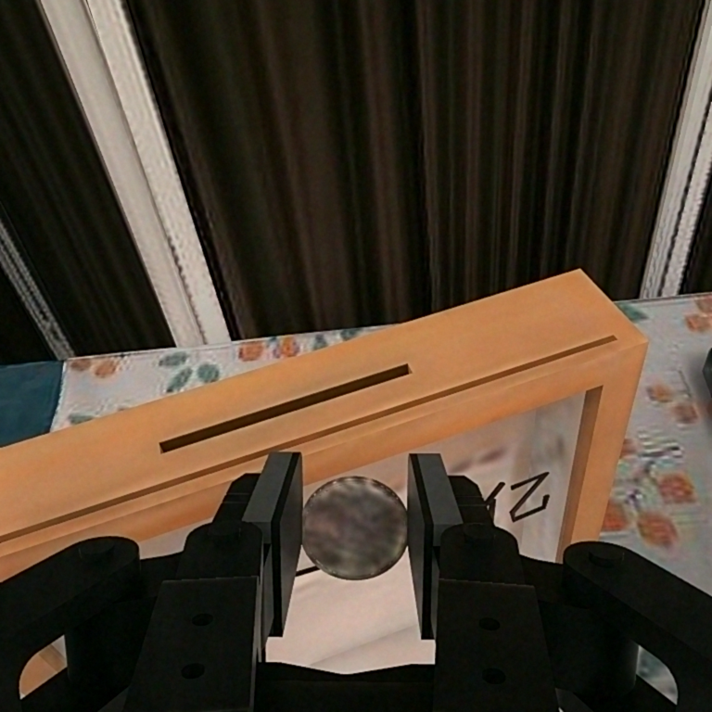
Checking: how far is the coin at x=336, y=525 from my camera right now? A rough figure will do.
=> 16 centimeters
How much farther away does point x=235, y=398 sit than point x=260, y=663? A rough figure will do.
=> 13 centimeters
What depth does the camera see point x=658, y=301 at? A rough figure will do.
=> 54 centimeters
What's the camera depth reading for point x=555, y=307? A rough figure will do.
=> 23 centimeters
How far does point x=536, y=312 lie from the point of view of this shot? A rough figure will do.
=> 22 centimeters
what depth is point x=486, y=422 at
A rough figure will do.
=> 21 centimeters
